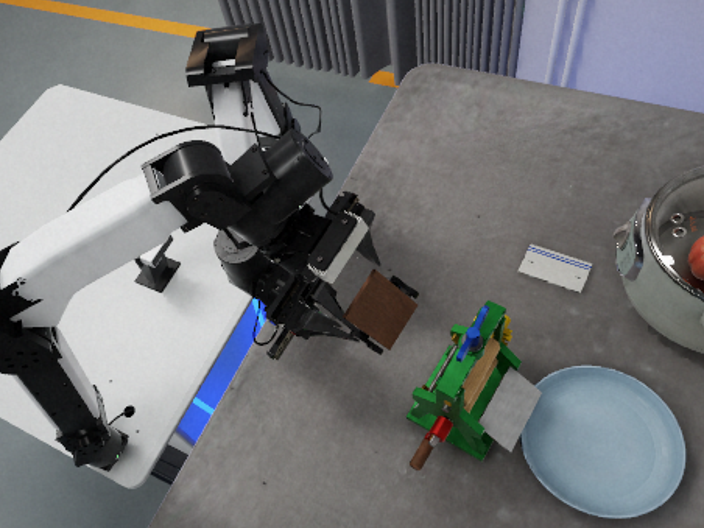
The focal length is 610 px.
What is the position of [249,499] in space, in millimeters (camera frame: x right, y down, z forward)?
(-143, 330, 839)

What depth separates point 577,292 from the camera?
948 mm

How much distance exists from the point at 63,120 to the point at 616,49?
1.519 meters

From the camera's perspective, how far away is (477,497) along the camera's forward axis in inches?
31.85

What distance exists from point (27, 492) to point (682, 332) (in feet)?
5.493

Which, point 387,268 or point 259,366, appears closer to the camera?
point 259,366

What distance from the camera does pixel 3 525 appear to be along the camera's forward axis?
5.272 feet

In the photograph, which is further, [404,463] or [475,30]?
[475,30]

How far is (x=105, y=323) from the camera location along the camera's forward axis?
3.322ft

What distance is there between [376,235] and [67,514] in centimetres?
123.2

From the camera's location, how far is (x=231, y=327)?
98.9 cm

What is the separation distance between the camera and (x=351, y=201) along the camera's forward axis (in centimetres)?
67.4

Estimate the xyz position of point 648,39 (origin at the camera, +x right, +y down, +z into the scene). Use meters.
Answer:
(0.817, -0.620, 1.771)

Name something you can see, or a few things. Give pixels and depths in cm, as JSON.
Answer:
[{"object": "board", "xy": [385, 299], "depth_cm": 74.3}, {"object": "steamer", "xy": [634, 257], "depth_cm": 85.1}, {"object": "crank", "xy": [441, 425], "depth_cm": 77.3}, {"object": "green bracket", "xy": [446, 382], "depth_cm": 70.0}, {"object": "blue plate", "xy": [612, 441], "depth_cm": 82.4}, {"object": "white rectangular card", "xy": [544, 260], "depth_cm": 98.2}]

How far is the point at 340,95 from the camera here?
234.4 cm

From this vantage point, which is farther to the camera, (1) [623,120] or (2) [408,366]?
(1) [623,120]

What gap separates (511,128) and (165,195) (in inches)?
31.34

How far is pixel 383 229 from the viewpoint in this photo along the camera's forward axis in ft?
3.470
